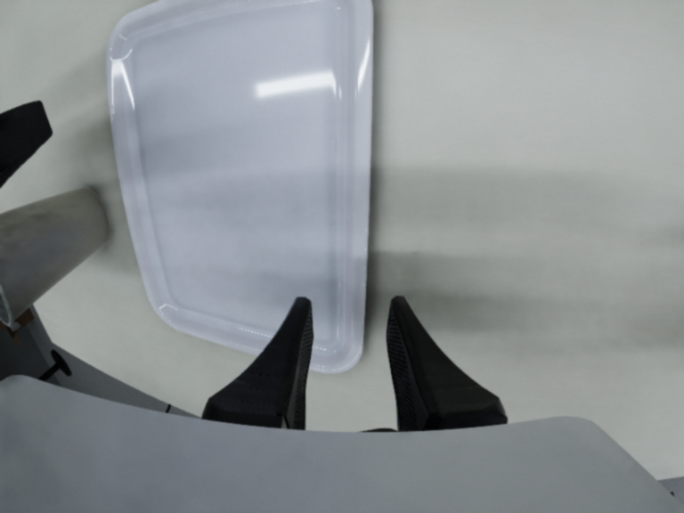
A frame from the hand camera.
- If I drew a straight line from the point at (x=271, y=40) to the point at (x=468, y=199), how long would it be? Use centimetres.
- The distance is about 13.6 cm.
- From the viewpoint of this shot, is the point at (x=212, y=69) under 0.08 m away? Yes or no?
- No
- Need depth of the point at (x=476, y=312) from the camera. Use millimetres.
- It's about 200 mm away.
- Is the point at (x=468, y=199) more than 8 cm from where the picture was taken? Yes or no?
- Yes
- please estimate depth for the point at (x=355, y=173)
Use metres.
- Looks like 0.173 m.
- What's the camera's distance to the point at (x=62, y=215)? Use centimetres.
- About 22.0 cm from the camera.
